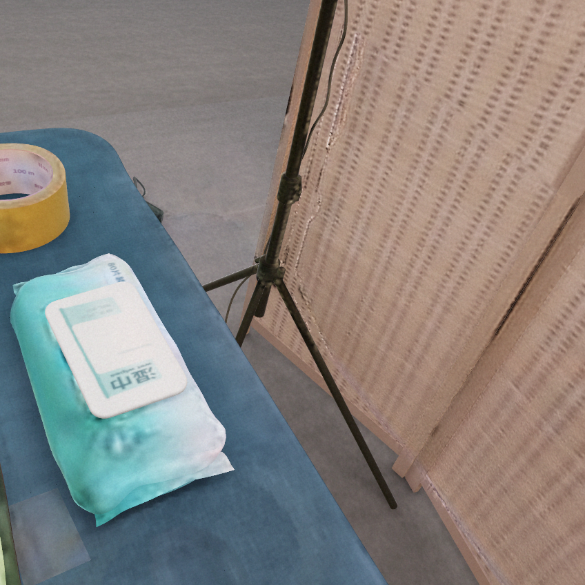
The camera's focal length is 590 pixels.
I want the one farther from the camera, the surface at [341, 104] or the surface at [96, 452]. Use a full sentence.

Of the surface at [341, 104] and the surface at [96, 452], the more distant from the viewpoint is the surface at [341, 104].

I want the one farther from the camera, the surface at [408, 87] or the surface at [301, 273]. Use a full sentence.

Of the surface at [408, 87] and the surface at [301, 273], the more distant from the viewpoint is the surface at [301, 273].

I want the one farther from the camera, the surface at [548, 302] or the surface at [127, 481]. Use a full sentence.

Of the surface at [548, 302] and the surface at [127, 481], the more distant from the viewpoint is the surface at [548, 302].

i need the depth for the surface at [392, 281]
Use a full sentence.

The z-distance from the camera to the surface at [392, 281] is 109.5 centimeters.

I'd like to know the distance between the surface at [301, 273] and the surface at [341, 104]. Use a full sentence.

The actual distance between the surface at [301, 273] and the surface at [341, 104] is close to 39.3 centimeters.

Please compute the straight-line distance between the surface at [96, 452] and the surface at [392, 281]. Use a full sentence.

The Euclidean distance from the surface at [96, 452] to the surface at [392, 281] measures 81.5 centimeters.

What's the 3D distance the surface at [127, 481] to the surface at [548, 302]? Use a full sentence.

Going straight from the surface at [127, 481] to the surface at [548, 302] covers 71.9 centimeters.

